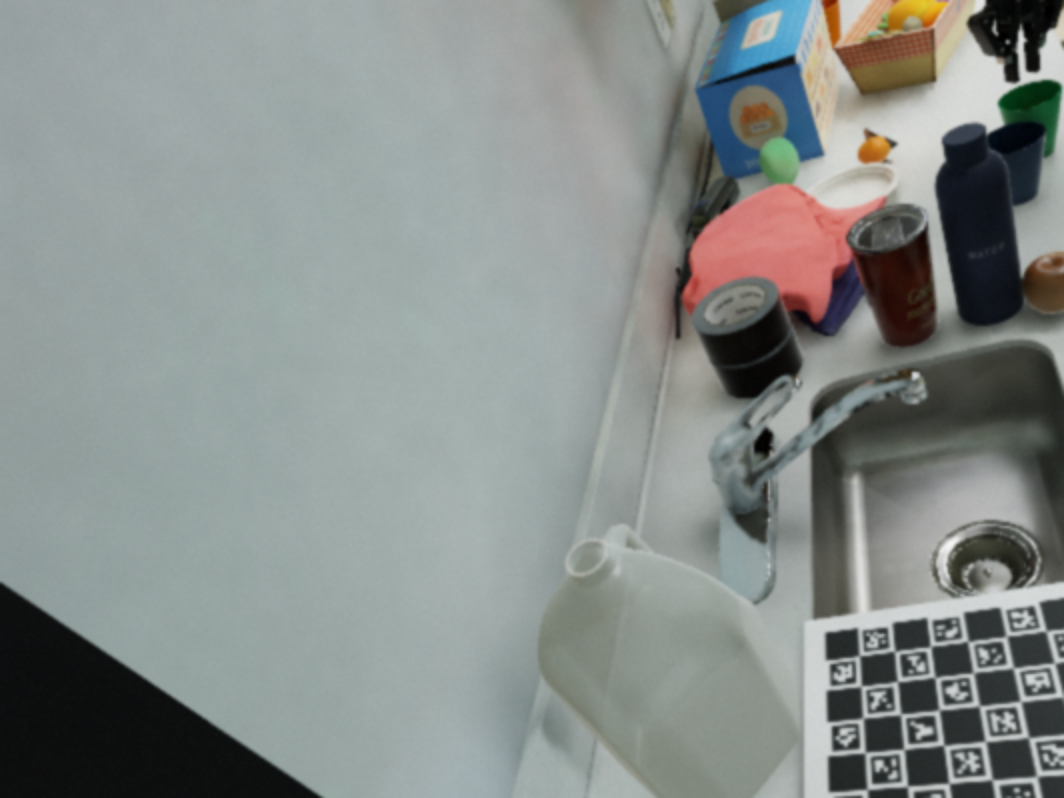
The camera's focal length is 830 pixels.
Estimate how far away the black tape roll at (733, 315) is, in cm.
100.5
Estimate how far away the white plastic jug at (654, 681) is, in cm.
60.0
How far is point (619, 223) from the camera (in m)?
1.151
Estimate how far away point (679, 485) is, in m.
0.998
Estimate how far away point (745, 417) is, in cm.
84.6
